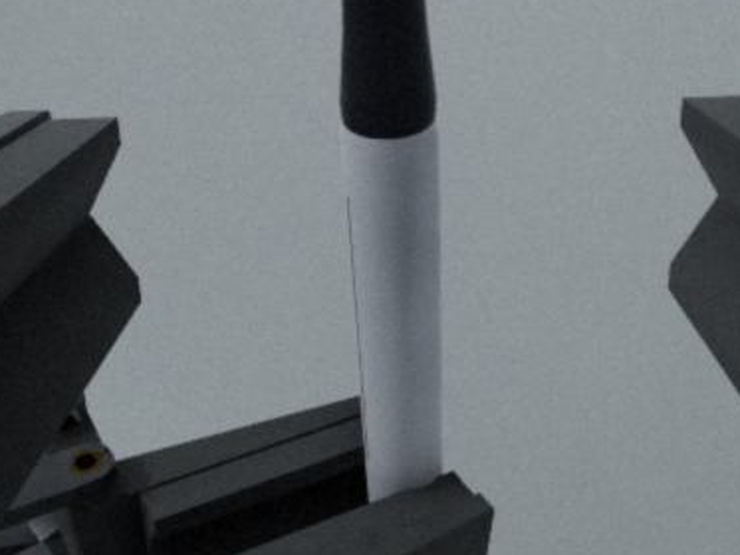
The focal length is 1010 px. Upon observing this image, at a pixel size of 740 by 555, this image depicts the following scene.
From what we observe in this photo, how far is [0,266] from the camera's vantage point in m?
0.078

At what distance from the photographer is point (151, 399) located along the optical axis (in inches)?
18.28

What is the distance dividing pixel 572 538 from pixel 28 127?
31.5 centimetres

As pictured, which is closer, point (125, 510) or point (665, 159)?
point (125, 510)

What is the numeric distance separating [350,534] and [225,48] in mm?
293

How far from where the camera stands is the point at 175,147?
1.463ft

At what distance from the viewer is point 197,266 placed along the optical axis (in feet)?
1.462

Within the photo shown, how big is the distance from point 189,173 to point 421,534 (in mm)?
293

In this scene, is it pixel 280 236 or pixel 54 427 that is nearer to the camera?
pixel 54 427

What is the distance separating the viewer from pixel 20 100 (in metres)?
0.487

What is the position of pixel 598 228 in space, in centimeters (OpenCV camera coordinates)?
(8.1, -1.7, 36.1)

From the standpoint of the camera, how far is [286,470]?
0.192m

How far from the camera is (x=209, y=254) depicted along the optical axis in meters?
0.442

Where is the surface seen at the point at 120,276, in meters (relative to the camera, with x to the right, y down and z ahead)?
(-0.027, 0.000, 0.109)

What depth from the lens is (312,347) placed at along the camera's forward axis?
0.421m

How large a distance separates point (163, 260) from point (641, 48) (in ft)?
0.739

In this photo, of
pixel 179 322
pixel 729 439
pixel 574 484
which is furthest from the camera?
pixel 179 322
